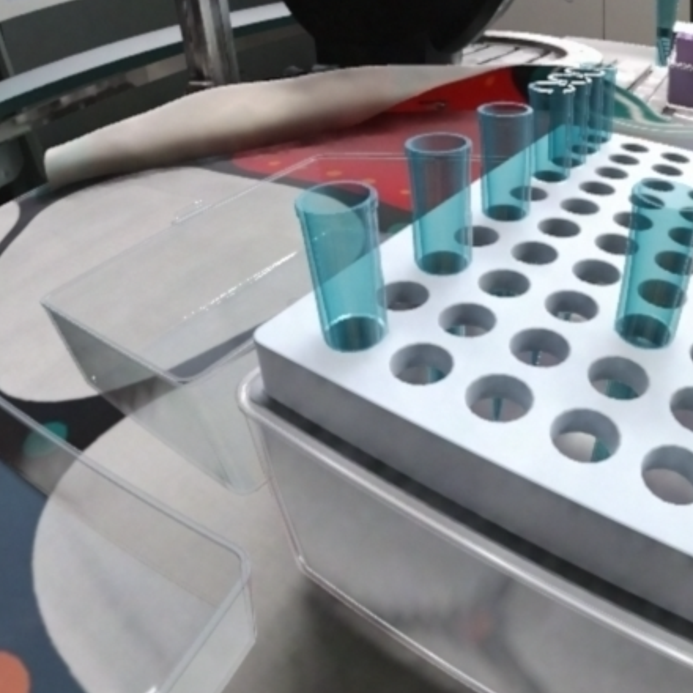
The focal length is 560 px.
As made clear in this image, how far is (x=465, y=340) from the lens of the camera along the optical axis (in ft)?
0.23

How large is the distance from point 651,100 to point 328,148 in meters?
0.27

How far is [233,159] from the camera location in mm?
322

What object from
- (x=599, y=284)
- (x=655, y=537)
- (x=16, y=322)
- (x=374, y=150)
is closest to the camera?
(x=655, y=537)

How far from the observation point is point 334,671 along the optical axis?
0.302 feet

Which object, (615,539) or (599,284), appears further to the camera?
(599,284)

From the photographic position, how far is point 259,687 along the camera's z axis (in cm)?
9.0

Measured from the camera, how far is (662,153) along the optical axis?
0.12 metres

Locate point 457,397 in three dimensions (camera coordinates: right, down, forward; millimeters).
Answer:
(12, 6, 61)

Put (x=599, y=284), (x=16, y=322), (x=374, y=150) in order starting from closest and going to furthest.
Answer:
(x=599, y=284) < (x=16, y=322) < (x=374, y=150)

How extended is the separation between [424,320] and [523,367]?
15 mm

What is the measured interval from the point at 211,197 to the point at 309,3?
25.9 centimetres

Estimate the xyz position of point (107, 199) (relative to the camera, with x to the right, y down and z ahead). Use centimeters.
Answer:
(-13.8, -8.4, 29.7)

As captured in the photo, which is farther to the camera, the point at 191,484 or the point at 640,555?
the point at 191,484

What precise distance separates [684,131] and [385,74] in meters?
0.20

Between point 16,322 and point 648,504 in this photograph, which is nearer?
point 648,504

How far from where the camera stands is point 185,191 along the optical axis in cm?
28.9

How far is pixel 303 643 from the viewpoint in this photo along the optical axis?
0.10m

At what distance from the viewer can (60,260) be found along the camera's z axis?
0.789 feet

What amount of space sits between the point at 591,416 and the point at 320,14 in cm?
46.1

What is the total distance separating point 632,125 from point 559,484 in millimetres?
353

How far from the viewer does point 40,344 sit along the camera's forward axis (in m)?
0.19

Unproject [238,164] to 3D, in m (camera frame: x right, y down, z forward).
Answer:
(-0.063, -0.106, 0.313)
